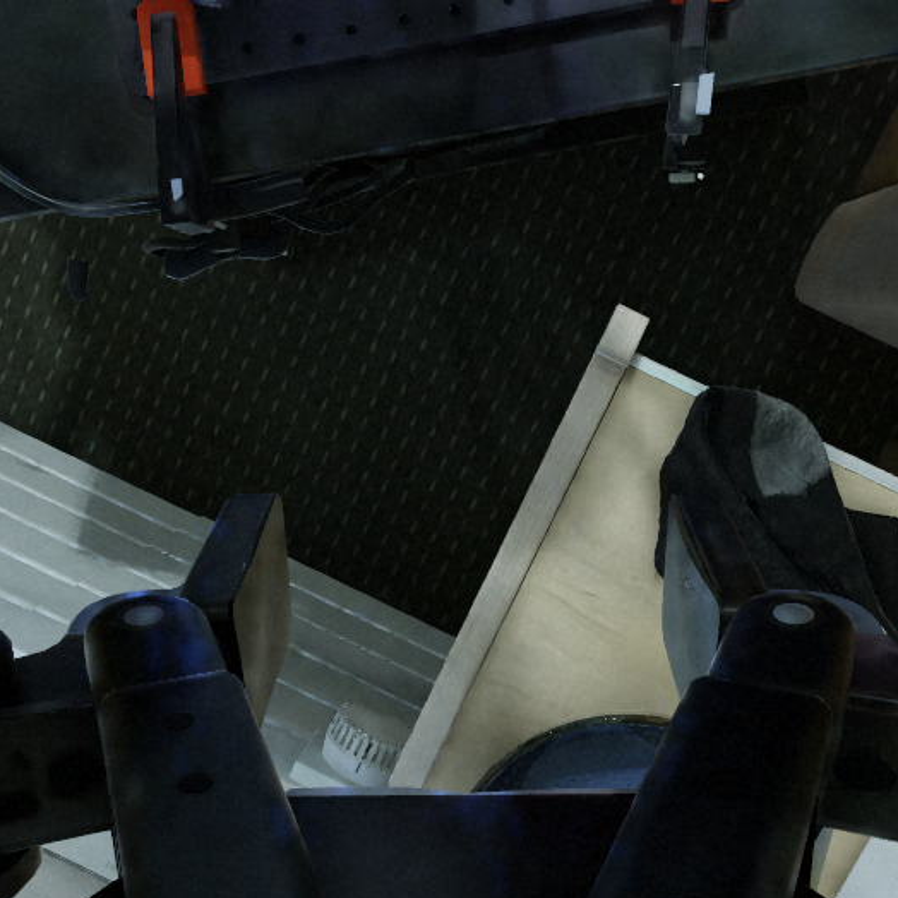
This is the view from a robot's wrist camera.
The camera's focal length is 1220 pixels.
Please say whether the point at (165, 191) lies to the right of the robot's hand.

Nope.

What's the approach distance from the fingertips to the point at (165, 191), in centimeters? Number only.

42.1

